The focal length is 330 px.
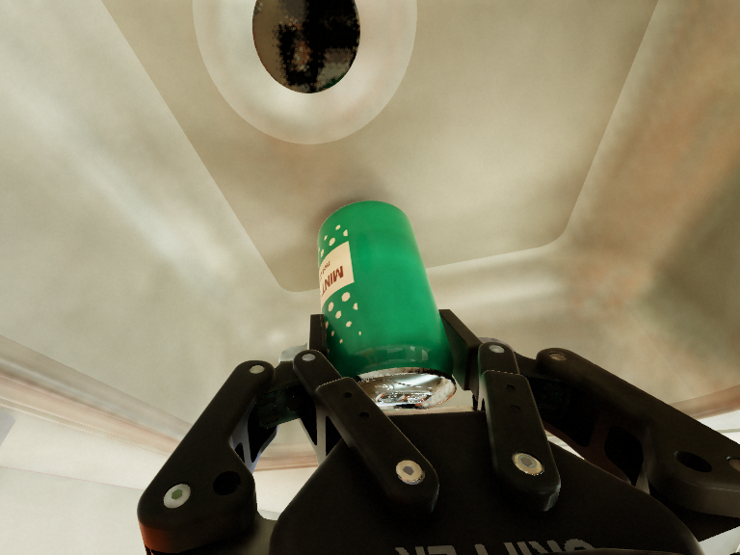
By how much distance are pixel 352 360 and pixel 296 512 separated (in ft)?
0.22

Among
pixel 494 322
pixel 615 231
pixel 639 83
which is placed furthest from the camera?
pixel 494 322

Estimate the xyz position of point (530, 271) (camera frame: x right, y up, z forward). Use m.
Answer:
(0.115, 0.005, 0.270)

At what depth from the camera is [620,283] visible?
25.7 cm

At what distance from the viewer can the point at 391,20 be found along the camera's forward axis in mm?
137

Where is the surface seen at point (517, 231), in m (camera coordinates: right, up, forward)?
(0.095, 0.031, 0.241)

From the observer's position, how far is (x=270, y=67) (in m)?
0.15

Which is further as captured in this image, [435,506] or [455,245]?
[455,245]

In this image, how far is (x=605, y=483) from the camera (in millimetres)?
81

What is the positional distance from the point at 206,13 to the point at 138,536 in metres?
0.43

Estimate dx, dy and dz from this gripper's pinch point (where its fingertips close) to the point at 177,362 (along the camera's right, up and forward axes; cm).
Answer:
(-11.7, -2.6, 0.8)

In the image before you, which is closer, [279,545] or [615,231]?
[279,545]

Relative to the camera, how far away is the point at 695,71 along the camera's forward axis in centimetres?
16.5

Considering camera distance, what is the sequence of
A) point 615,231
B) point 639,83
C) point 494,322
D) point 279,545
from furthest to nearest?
point 494,322
point 615,231
point 639,83
point 279,545

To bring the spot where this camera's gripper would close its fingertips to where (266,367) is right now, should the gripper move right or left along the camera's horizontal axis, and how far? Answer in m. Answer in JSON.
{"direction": "left", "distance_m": 0.038}

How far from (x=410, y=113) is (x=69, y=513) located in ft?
1.26

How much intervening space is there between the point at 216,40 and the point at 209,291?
5.77 inches

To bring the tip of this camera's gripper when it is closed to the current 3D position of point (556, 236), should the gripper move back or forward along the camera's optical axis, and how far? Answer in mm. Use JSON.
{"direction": "forward", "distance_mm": 76}

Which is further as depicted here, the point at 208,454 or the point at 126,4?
the point at 126,4

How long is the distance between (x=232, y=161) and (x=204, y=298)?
0.318 ft

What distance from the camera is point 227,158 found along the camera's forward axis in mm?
167

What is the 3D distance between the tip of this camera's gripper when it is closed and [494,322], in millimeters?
133

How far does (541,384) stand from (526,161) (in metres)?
0.13

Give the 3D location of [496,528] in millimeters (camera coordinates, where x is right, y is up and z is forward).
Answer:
(23, -48, 68)

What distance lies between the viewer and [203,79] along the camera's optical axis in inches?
5.42

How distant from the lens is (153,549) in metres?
0.06

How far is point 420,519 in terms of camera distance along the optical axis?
0.07 meters
